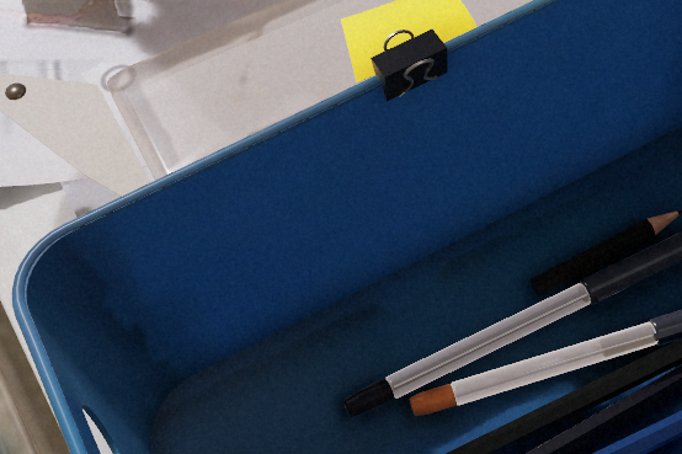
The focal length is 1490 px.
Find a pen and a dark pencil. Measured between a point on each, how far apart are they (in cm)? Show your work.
Pen: at (563, 304), depth ≈ 51.8 cm
Dark pencil: at (577, 438), depth ≈ 48.7 cm
Gap across the image ≈ 4.1 cm
Depth gap = 51.8 − 48.7 = 3.1 cm
Distance = √(gap across the image² + depth gap²) = √(4.1² + 3.1²) = 5.1 cm
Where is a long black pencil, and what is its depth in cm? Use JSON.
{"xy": [552, 417], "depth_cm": 49.0}
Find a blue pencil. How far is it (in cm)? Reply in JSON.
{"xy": [662, 437], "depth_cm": 48.6}
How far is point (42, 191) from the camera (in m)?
0.592
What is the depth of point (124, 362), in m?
0.495
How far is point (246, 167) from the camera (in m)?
0.474
